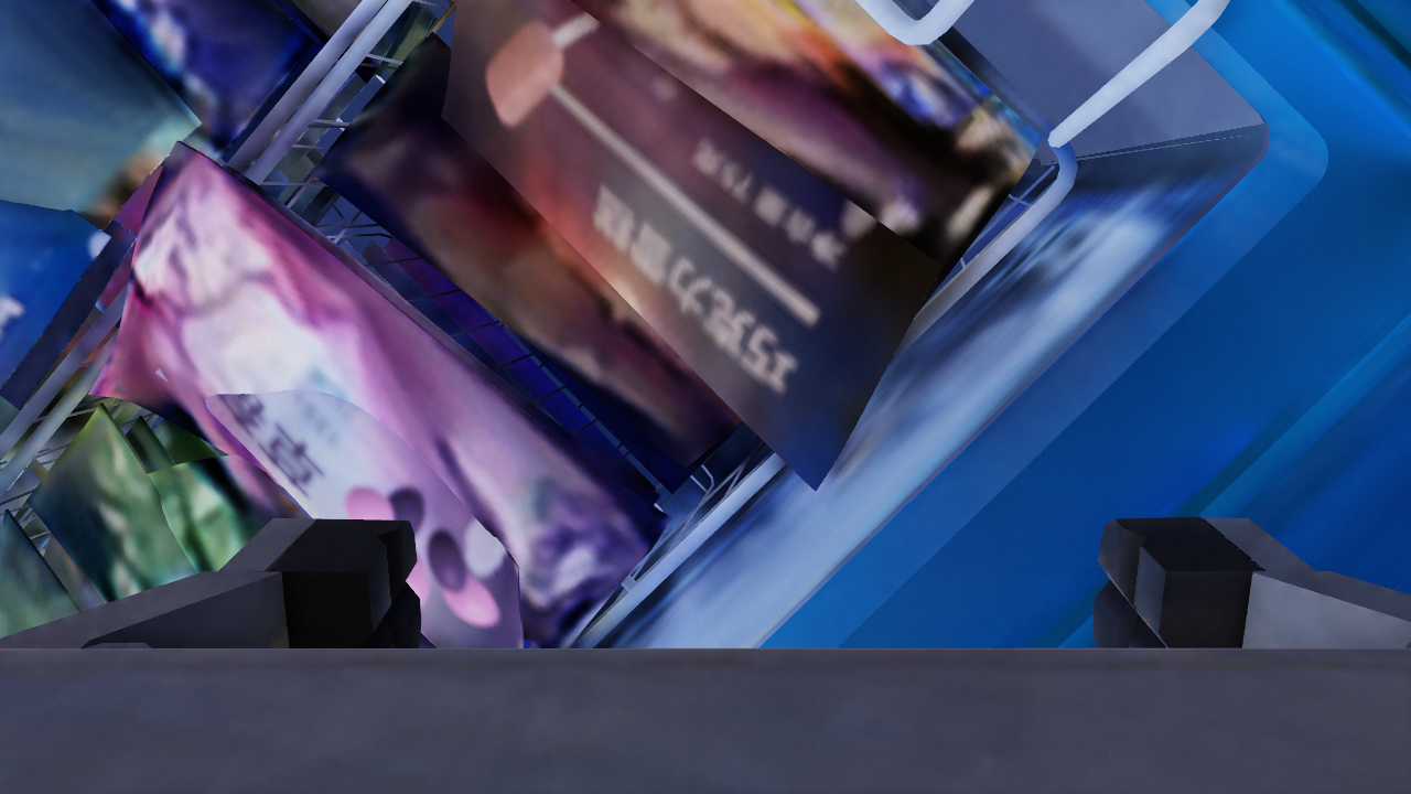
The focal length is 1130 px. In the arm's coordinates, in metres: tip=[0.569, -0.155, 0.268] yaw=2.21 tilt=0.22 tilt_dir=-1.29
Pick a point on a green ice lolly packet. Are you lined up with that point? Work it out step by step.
Green ice lolly packet: at (117, 501)
Going straight down, the gripper lands at: (869, 340)
Gap right in the image ≈ -0.255 m
Gap up in the image ≈ -0.062 m
Image right, in the arm's axes = (cos(yaw), sin(yaw)) = (cos(2.21), sin(2.21)) = (-0.597, 0.803)
Image up, in the arm's axes = (-sin(yaw), cos(yaw)) = (-0.803, -0.597)
Move = gap right · image right + gap up · image up = -0.255 · (-0.597, 0.803) + (-0.062) · (-0.803, -0.597) = (0.202, -0.168) m
New position = tip + move = (0.569, -0.155) + (0.202, -0.168) = (0.771, -0.323) m
Distance to move = √(0.202² + (-0.168)²) = 0.263 m
Lined up (within 0.02 m)? 0.263 ≥ 0.02, so no
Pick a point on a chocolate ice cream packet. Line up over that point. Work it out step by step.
Chocolate ice cream packet: at (822, 302)
Going straight down, the gripper lands at: (869, 340)
Gap right in the image ≈ -0.013 m
Gap up in the image ≈ 0.011 m
Image right, in the arm's axes = (cos(yaw), sin(yaw)) = (cos(2.21), sin(2.21)) = (-0.597, 0.803)
Image up, in the arm's axes = (-sin(yaw), cos(yaw)) = (-0.803, -0.597)
Move = gap right · image right + gap up · image up = -0.013 · (-0.597, 0.803) + 0.011 · (-0.803, -0.597) = (-0.001, -0.017) m
New position = tip + move = (0.569, -0.155) + (-0.001, -0.017) = (0.568, -0.172) m
Distance to move = √((-0.001)² + (-0.017)²) = 0.017 m
Lined up already (within 0.02 m)? 0.017 < 0.02, so yes
